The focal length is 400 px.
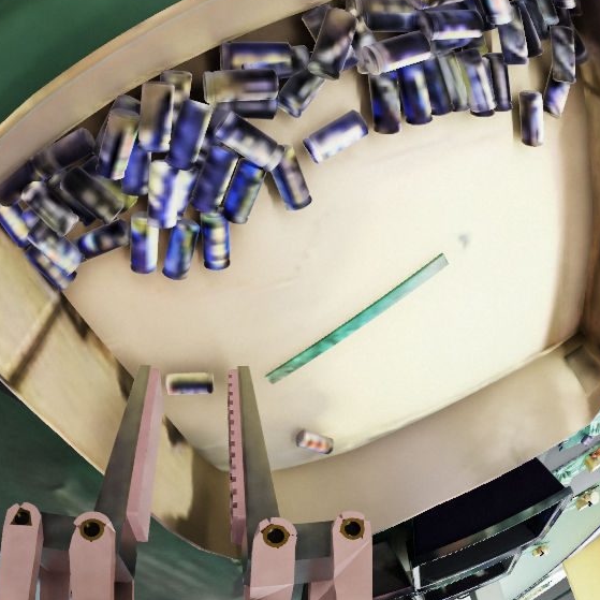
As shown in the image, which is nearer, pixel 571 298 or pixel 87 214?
pixel 87 214

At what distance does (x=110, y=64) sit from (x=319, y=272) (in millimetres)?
93

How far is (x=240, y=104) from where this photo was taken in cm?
9.2

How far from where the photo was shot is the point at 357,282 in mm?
140

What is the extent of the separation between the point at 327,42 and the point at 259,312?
0.090m

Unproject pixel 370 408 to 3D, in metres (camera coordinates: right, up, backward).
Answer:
(0.034, -0.050, -0.180)

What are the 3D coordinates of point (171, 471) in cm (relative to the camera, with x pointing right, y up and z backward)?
(-5.1, -7.3, -14.9)

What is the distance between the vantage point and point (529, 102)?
106mm

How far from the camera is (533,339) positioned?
0.584 ft

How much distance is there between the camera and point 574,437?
0.827 feet

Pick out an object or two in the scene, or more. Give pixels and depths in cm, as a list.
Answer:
- yellow box [574,562]: 74.9 cm

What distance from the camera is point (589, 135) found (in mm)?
123

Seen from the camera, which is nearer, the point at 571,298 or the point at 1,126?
the point at 1,126

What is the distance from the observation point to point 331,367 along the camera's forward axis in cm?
16.0

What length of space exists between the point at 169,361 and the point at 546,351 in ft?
0.618

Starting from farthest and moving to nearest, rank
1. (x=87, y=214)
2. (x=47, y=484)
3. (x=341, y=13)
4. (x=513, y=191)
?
(x=47, y=484) → (x=513, y=191) → (x=87, y=214) → (x=341, y=13)

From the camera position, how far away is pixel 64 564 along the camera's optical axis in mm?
73

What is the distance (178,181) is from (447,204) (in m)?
0.088
